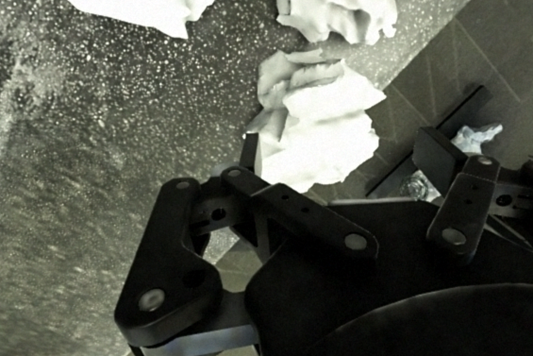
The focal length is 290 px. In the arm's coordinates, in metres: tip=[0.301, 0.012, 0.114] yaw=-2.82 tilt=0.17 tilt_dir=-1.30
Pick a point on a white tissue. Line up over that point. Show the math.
White tissue: at (332, 102)
Where the gripper would land: (321, 116)
Gap right in the image ≈ 0.008 m
Gap up in the image ≈ 0.011 m
Image right, in the arm's axes = (cos(yaw), sin(yaw)) = (cos(-2.82), sin(-2.82)) = (-0.949, -0.316)
Image up, in the arm's axes = (-sin(yaw), cos(yaw)) = (0.316, -0.949)
Move = gap right · image right + gap up · image up = 0.008 · (-0.949, -0.316) + 0.011 · (0.316, -0.949) = (-0.004, -0.013) m
Target = tip + move = (0.301, 0.012) + (-0.004, -0.013) = (0.297, -0.001) m
Length of the move = √((-0.004)² + (-0.013)²) = 0.014 m
Already lined up (within 0.02 m)? 0.014 < 0.02, so yes
